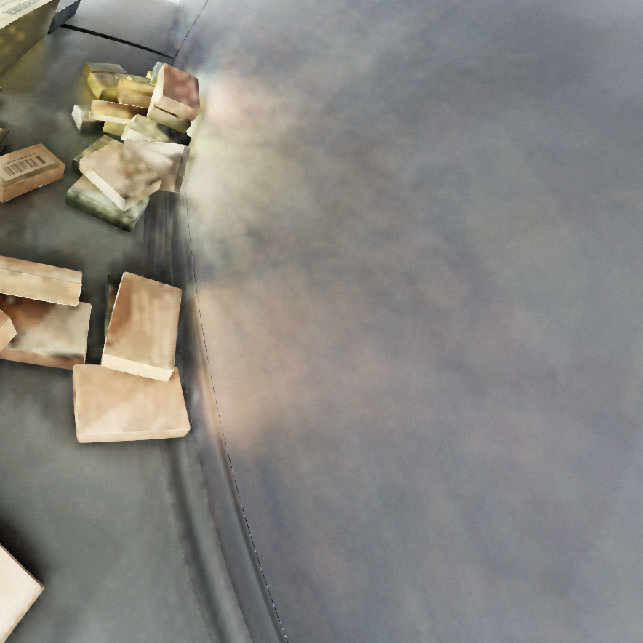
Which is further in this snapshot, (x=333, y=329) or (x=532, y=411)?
(x=333, y=329)

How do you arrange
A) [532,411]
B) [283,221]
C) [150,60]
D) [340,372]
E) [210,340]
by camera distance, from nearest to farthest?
[532,411], [340,372], [283,221], [210,340], [150,60]

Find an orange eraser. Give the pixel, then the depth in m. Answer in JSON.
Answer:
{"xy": [27, 170], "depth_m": 0.143}

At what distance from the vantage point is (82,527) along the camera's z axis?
90 mm

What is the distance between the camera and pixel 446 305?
6.0 cm

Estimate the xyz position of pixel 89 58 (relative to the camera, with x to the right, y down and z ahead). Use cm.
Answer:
(-23.0, -25.8, 26.3)

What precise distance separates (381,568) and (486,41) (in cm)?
10.6

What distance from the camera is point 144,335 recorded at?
0.13 metres

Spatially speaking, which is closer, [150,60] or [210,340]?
[210,340]

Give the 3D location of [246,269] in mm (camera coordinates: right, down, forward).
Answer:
(-23, -16, 116)

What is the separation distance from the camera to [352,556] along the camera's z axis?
0.07 meters

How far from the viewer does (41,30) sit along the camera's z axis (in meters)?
0.22

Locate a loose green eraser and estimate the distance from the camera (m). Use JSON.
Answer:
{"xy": [81, 196], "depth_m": 0.158}

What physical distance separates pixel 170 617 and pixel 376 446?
9.2 cm

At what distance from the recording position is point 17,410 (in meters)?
0.10

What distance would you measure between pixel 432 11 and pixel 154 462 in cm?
15.9

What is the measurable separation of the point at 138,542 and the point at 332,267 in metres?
0.10

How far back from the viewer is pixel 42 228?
14.3 cm

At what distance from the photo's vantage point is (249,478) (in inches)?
4.01
